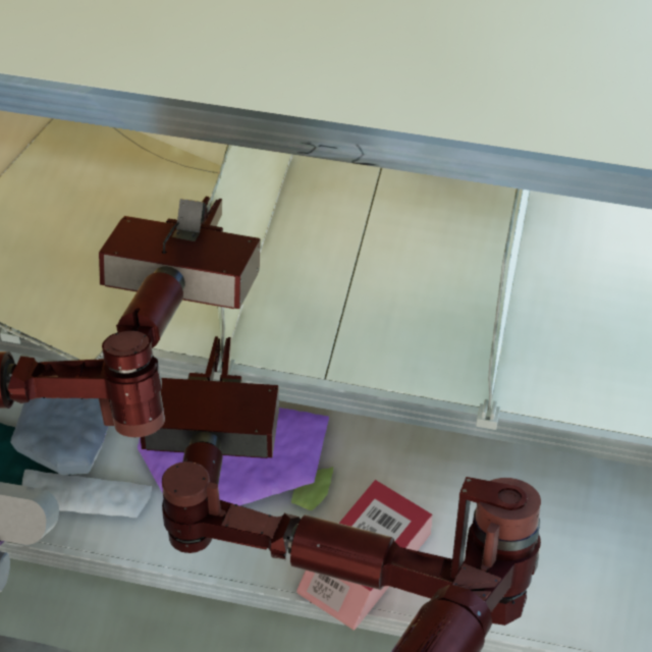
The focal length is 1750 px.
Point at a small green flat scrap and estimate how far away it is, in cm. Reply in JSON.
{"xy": [321, 483], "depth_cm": 283.7}
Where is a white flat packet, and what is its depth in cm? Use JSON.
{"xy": [128, 504], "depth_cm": 281.5}
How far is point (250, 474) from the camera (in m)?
2.833
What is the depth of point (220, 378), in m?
2.168
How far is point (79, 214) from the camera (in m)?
2.411
